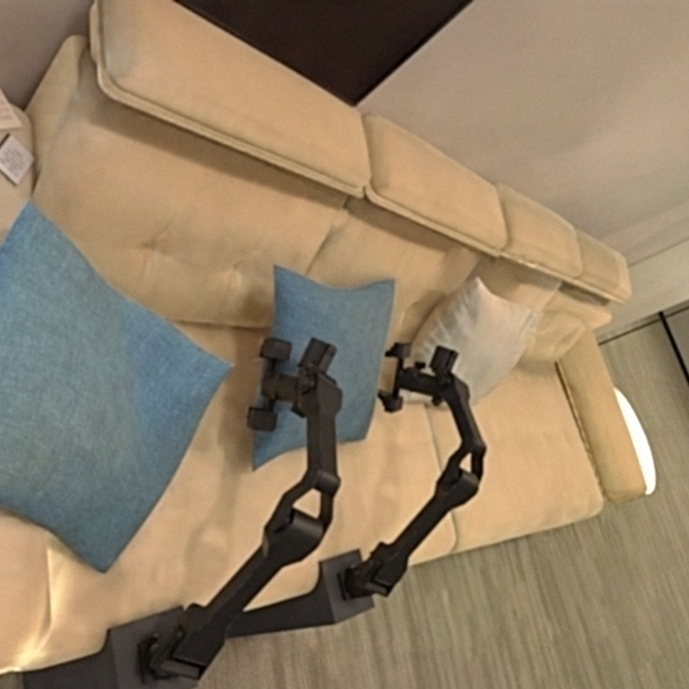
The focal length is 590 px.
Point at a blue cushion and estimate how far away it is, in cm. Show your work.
Position in the image: (128, 384)
Endpoints: (5, 506), (124, 295)
Size in pixels = sqrt((124 - 5)^2 + (506 - 295)^2) = 242 px
True size: about 35.9 cm
Depth = focal length * true size / size in pixels = 590 * 35.9 / 242 = 87.5 cm
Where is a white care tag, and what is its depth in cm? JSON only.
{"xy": [15, 159], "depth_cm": 99.9}
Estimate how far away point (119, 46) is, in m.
0.890
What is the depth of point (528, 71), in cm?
141.1
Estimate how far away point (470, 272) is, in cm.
175.7
